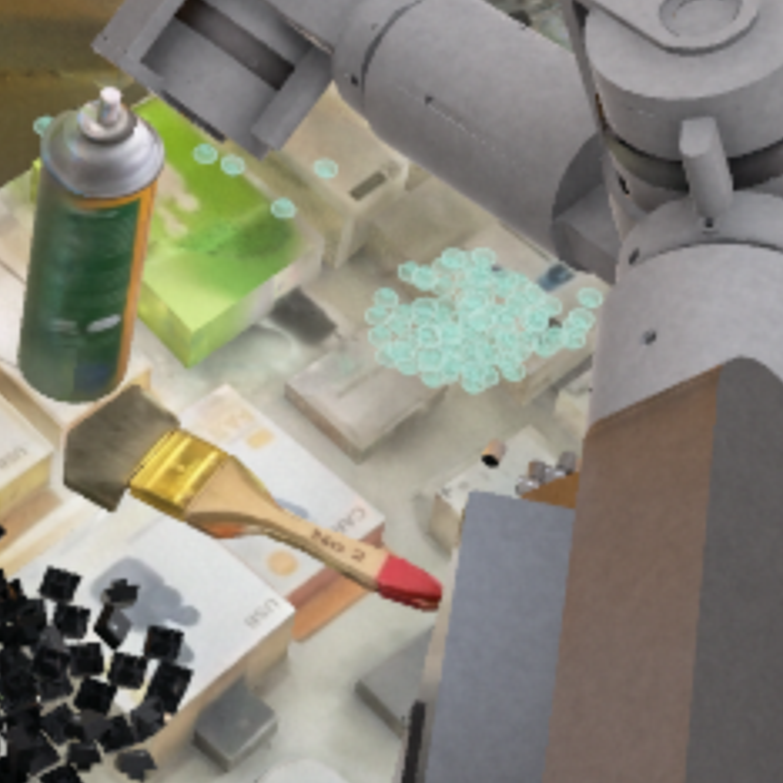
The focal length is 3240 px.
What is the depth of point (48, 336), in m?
1.660
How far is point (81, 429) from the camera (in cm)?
167.2
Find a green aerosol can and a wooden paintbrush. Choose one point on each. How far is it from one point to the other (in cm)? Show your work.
Green aerosol can: at (85, 272), depth: about 161.5 cm
Wooden paintbrush: at (95, 470), depth: about 165.5 cm
Offset across the image: about 10.2 cm
Depth offset = 165.5 - 161.5 = 4.0 cm
Total distance = sqrt(offset across the image^2 + depth offset^2) = sqrt(10.2^2 + 4.0^2) = 11.0 cm
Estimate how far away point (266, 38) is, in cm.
141.0
